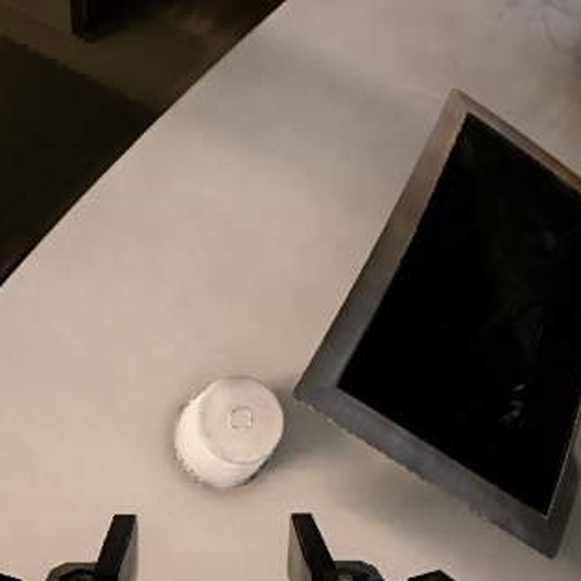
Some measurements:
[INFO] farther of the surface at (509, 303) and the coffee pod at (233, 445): The surface at (509, 303)
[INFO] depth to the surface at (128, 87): 144 cm
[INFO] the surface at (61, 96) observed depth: 137 cm
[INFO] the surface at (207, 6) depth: 168 cm
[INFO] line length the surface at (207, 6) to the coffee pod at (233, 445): 180 cm
